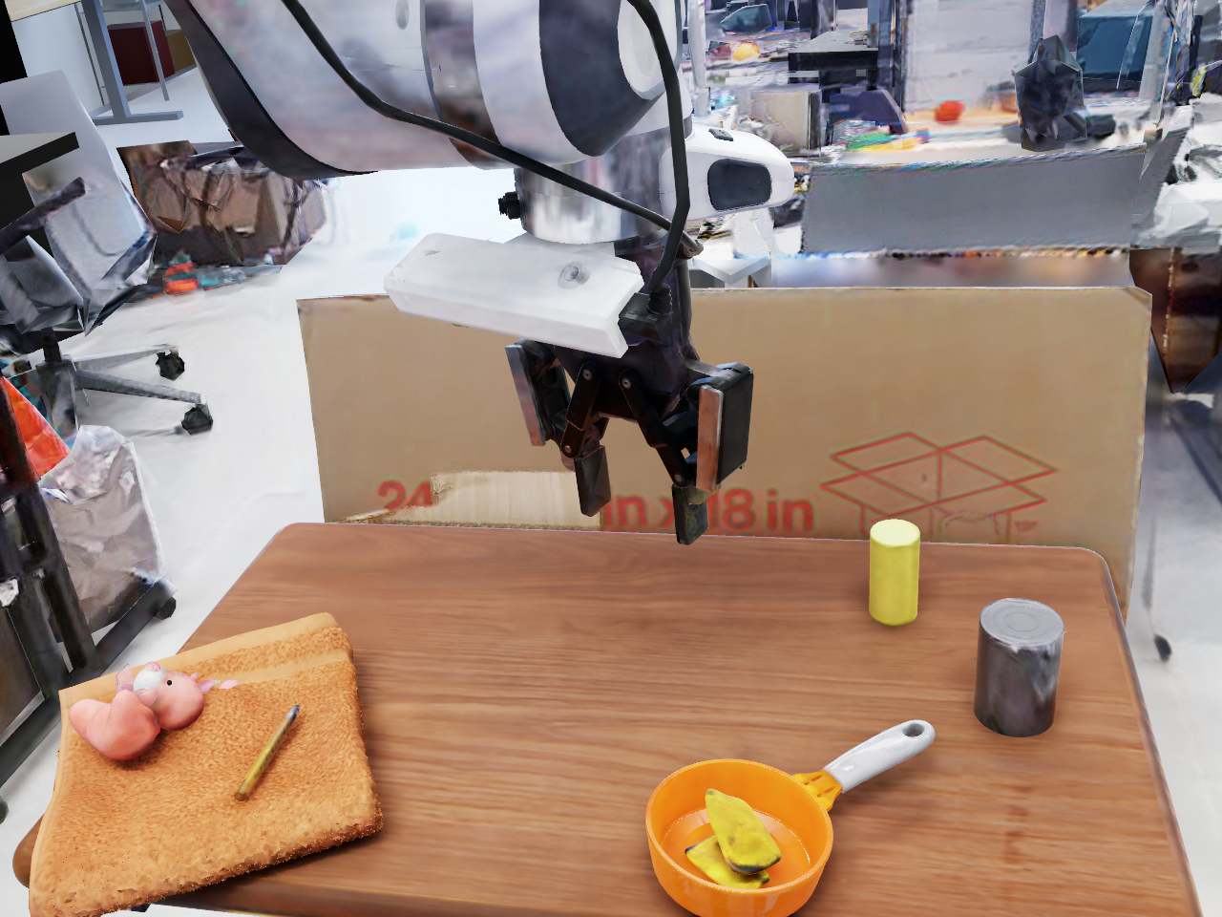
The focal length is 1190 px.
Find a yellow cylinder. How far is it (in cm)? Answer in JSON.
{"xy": [895, 610], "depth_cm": 73.6}
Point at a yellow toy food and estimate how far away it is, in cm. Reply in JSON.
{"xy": [735, 816], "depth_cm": 57.7}
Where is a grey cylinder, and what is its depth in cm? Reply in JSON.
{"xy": [1000, 698], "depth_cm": 63.9}
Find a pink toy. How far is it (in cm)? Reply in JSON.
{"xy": [153, 710], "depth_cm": 66.7}
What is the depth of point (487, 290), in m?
0.52
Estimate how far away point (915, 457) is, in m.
0.84
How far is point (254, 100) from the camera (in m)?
0.46
